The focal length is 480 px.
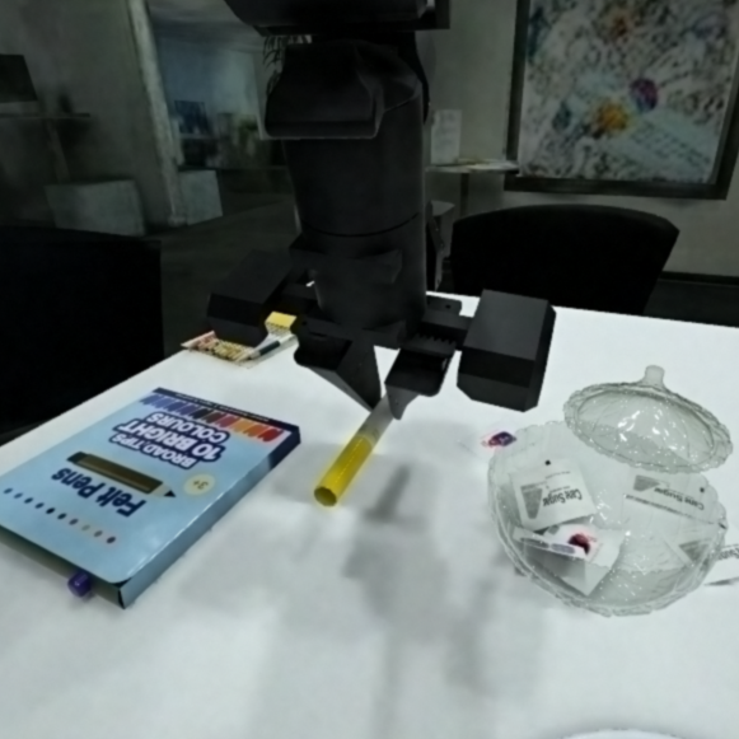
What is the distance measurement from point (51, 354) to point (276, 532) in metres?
0.736

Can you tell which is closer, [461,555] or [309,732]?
[309,732]

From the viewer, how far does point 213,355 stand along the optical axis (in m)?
0.564

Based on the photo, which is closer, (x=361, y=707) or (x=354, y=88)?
(x=354, y=88)

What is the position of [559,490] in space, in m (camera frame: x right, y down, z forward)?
(0.125, 0.079, 0.310)

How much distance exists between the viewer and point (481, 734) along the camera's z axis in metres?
0.214

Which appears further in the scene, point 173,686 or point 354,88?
point 173,686

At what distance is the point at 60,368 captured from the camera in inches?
34.30

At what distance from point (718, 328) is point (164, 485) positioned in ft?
2.086

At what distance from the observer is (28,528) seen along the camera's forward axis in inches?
12.43

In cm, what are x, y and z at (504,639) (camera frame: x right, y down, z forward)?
(7.0, 13.8, 25.0)

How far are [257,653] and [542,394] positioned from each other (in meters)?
0.325

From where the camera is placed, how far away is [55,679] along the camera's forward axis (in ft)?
0.819

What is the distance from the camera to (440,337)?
0.248 m

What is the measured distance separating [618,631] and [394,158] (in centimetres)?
25.7

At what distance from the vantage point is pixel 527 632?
0.252 m

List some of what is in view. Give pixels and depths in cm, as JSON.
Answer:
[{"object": "glass container", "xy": [688, 545], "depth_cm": 26.3}, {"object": "blue marker box", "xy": [144, 458], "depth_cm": 37.0}]

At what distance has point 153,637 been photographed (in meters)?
0.265
